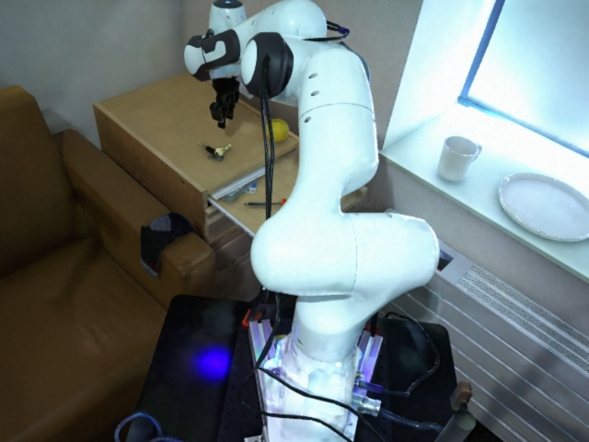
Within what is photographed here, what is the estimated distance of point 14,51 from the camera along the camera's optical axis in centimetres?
147.5

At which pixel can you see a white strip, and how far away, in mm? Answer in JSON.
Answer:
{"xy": [239, 181], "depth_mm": 1399}

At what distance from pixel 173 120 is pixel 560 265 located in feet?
3.806

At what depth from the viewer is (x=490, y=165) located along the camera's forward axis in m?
1.466

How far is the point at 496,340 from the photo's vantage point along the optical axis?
4.333 feet

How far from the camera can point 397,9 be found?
1217 millimetres

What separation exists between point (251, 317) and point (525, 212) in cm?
79.7

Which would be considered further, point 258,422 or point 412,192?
point 412,192

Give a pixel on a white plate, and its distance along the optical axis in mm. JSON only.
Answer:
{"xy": [558, 206], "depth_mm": 1346}

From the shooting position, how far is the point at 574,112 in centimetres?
142.2

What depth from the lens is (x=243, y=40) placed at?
92.9 cm

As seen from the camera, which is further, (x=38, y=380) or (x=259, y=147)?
(x=259, y=147)

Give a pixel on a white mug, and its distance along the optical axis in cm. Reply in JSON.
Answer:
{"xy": [456, 167], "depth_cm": 133.8}

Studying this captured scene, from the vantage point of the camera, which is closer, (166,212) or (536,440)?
(166,212)

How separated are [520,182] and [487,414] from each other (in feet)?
2.293

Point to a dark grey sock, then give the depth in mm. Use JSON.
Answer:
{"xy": [166, 229], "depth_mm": 1210}

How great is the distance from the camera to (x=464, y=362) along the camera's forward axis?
1.447 m

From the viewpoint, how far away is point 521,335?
1.256 metres

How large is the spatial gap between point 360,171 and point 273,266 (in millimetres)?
172

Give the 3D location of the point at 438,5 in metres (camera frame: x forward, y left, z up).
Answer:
(1.229, -0.359, 0.536)

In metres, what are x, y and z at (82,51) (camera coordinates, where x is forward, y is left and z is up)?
(1.632, 0.703, 0.562)
